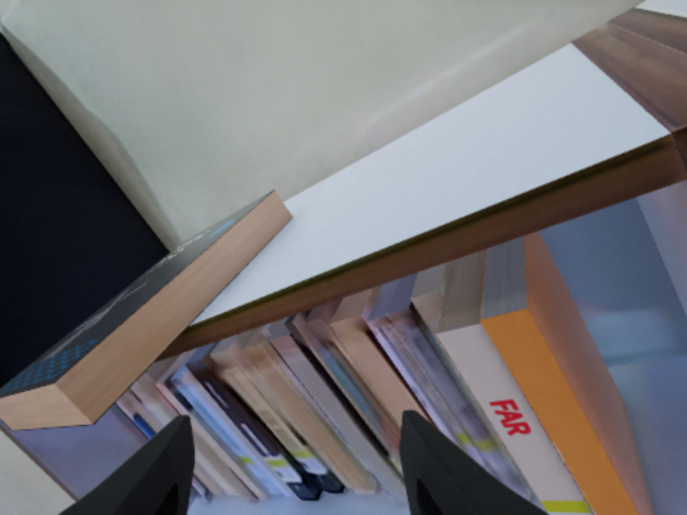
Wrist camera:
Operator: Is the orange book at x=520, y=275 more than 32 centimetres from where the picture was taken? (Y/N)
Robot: N
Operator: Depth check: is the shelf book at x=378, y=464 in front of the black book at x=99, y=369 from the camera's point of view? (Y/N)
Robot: N
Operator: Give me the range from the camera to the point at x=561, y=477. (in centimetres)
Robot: 27.9 centimetres
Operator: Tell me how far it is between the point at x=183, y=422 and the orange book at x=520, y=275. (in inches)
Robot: 8.2 inches
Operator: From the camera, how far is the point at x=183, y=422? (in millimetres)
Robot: 93 millimetres
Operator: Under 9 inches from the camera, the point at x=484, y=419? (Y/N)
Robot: N
